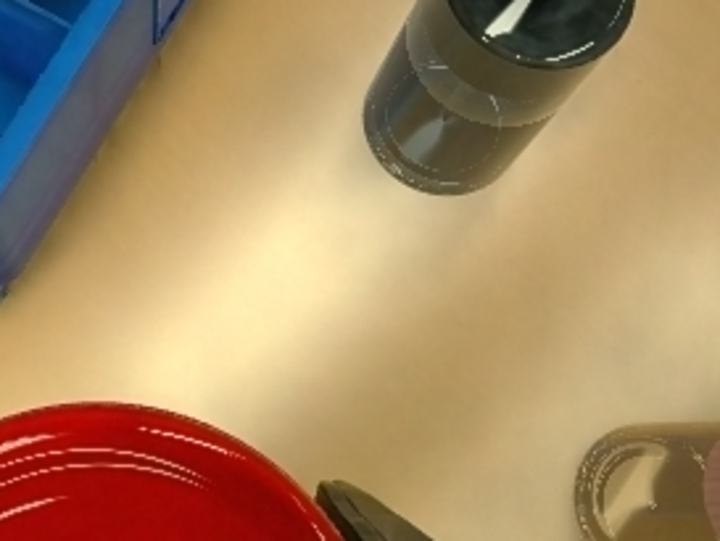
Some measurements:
As seen in the photo, which lies farther from the camera: the spot at (156, 460) or the spot at (233, 294)? -> the spot at (233, 294)
As seen in the photo, which lies farther from the camera: the spot at (262, 426) or the spot at (14, 122)? -> the spot at (262, 426)
As seen in the photo, which lies farther from the camera: the spot at (325, 30) or the spot at (312, 518)? -> the spot at (325, 30)
Where along the depth axis is the spot at (708, 159), counting from the camera? I need it in millimeters. -> 435 millimetres
Distance from the spot at (312, 518) to the spot at (156, 460)? I need it in millimeters. -> 18 millimetres
